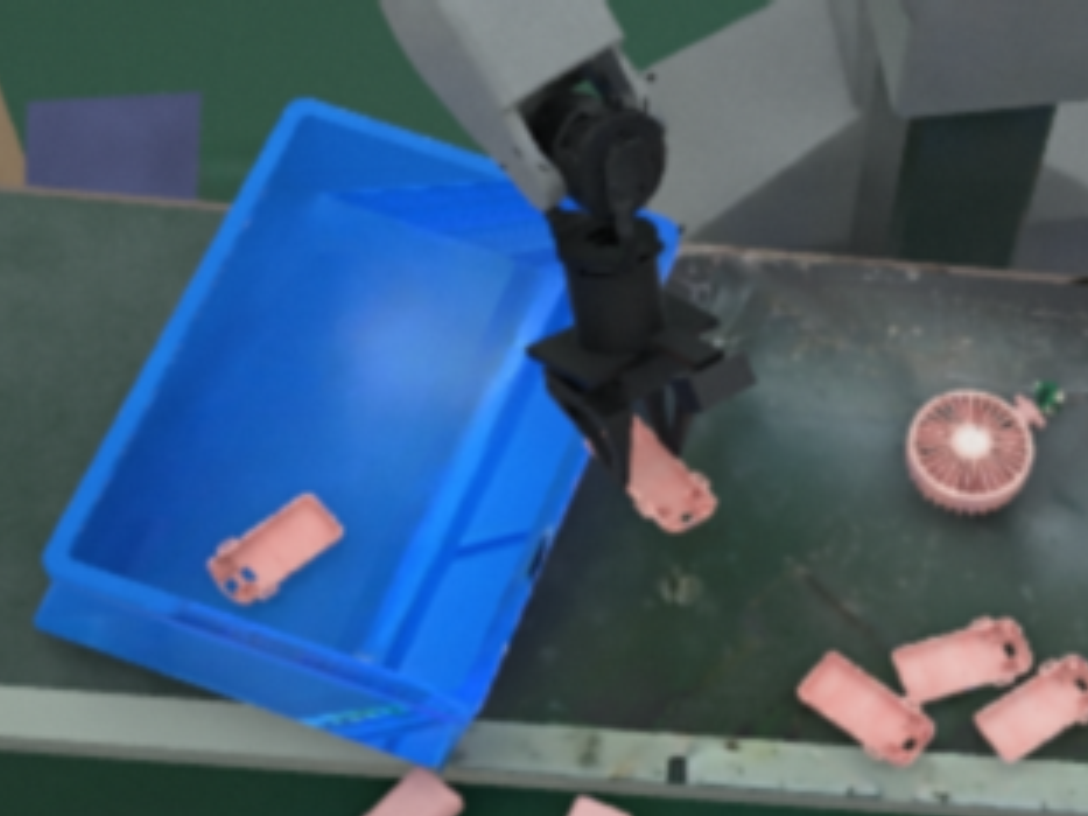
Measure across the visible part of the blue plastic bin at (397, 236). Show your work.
Real size ≈ 42.4 cm
Opposite edges: (234, 696), (469, 151)
Apparent size = √((469 - 234)² + (696 - 151)²) = 594 px
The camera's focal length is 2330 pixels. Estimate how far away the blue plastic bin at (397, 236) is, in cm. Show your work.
Depth = focal length × real size / apparent size = 2330 × 42.4 / 594 = 166.3 cm
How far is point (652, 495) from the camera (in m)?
1.486
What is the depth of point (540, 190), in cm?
133.7
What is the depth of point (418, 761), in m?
1.552
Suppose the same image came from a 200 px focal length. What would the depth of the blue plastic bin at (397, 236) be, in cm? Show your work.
Depth = focal length × real size / apparent size = 200 × 42.4 / 594 = 14.3 cm
